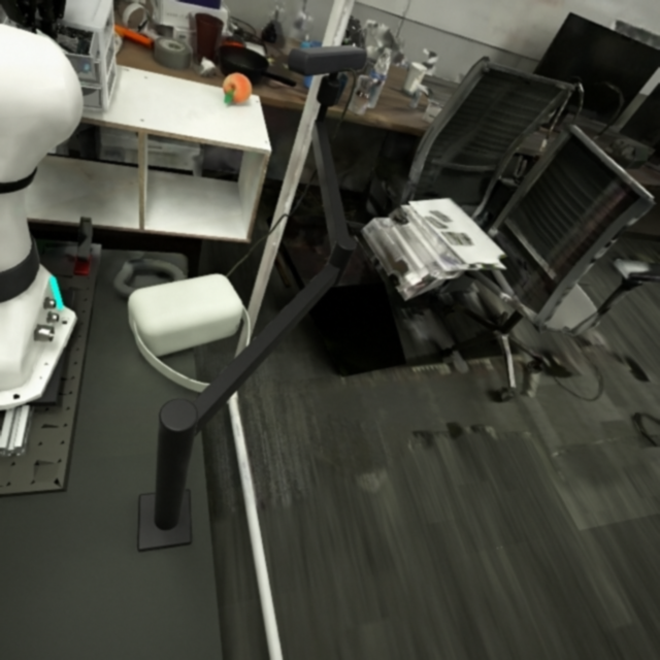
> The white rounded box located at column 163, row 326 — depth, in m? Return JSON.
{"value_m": 0.68}
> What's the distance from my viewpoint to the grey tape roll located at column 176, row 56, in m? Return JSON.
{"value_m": 1.41}
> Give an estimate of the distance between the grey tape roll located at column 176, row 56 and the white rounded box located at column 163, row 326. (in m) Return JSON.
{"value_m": 1.15}
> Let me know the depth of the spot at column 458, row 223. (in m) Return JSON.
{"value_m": 1.67}
